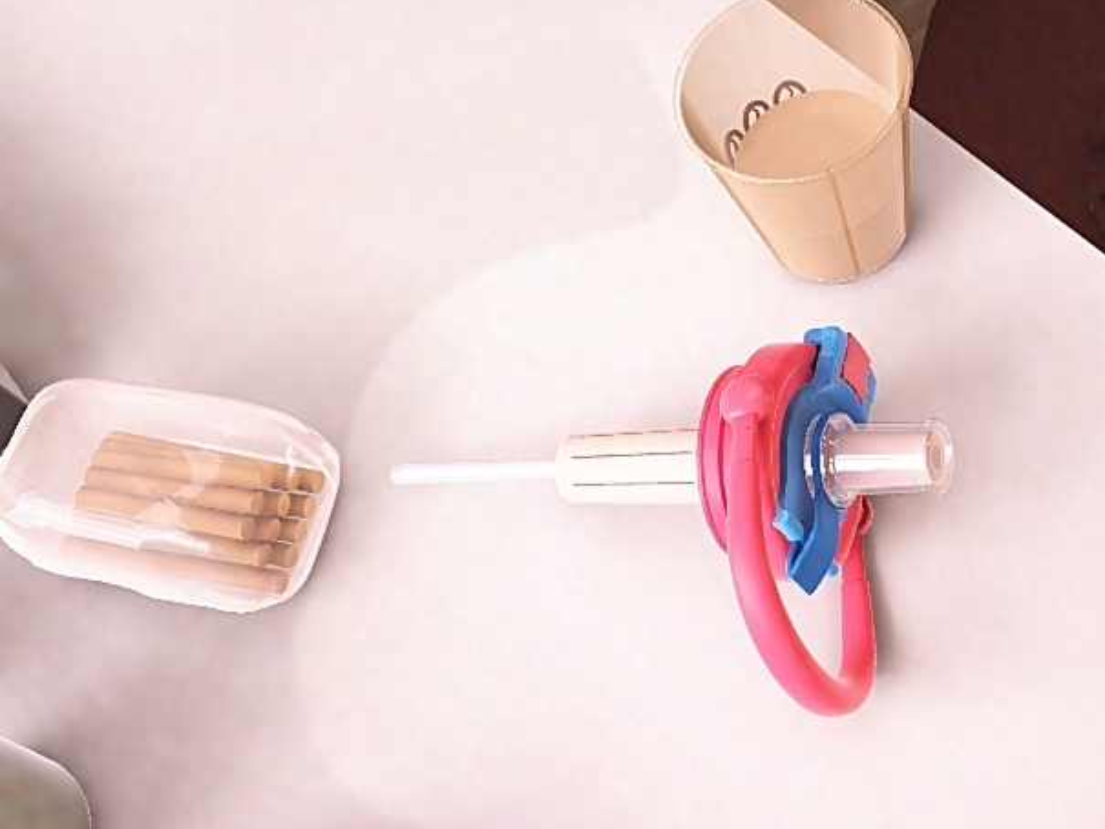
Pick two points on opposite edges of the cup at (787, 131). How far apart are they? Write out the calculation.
Real size ≈ 8.7 cm
Endpoints: (679, 129), (909, 135)
Size in pixels = √((909 - 679)² + (135 - 129)²) = 230 px
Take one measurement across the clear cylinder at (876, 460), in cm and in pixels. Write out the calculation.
Real size ≈ 5.3 cm
Endpoints: (803, 460), (952, 460)
Size in pixels = 952 - 803 = 149 px
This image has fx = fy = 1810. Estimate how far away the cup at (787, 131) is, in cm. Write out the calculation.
Depth = focal length × real size / size in pixels = 1810 × 8.7 / 230 = 68.5 cm
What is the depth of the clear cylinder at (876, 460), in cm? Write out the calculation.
Depth = focal length × real size / size in pixels = 1810 × 5.3 / 149 = 64.4 cm
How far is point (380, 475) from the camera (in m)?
0.76
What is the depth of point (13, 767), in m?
0.67
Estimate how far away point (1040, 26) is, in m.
1.52
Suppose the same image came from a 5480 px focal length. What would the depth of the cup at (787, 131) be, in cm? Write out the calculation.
Depth = focal length × real size / size in pixels = 5480 × 8.7 / 230 = 207.3 cm
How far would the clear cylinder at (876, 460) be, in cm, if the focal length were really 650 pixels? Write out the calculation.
Depth = focal length × real size / size in pixels = 650 × 5.3 / 149 = 23.1 cm
